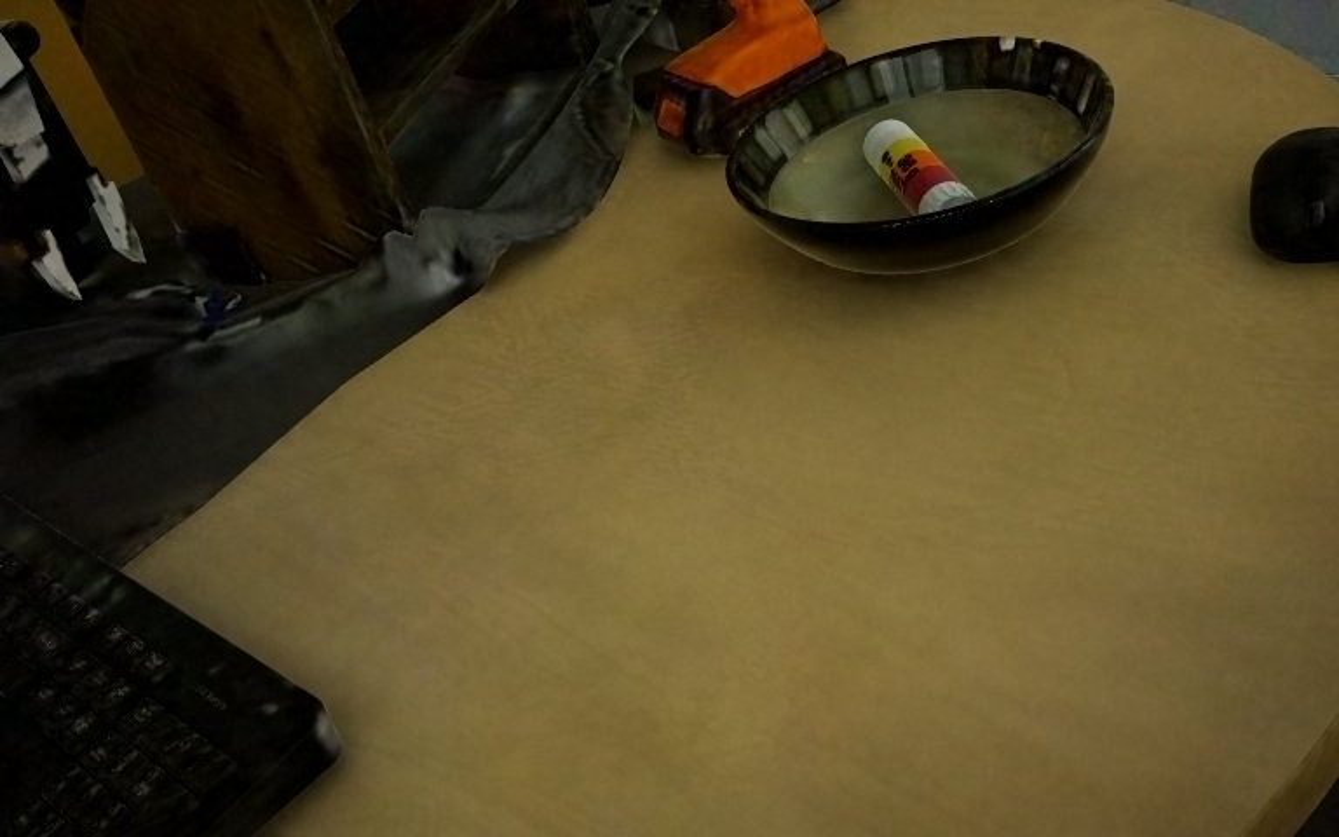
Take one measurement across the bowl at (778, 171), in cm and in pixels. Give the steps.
Physical span ~ 18.8 cm
Opposite edges: (739, 204), (1113, 110)
Span in the image = sqrt((1113 - 739)**2 + (204 - 110)**2) = 386 px
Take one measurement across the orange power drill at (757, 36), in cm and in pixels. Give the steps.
Physical span ~ 9.2 cm
Opposite edges: (681, 76), (810, 9)
Span in the image = sqrt((810 - 681)**2 + (76 - 9)**2) = 145 px
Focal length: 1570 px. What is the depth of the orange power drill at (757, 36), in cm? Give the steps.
Distance from the camera = focal length * physical span / span in the image = 1570 * 9.2 / 145 = 99.6 cm
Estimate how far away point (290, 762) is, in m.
0.612
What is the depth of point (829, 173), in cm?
87.9
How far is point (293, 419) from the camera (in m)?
0.876
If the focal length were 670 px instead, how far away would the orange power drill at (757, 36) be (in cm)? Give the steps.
Distance from the camera = focal length * physical span / span in the image = 670 * 9.2 / 145 = 42.5 cm
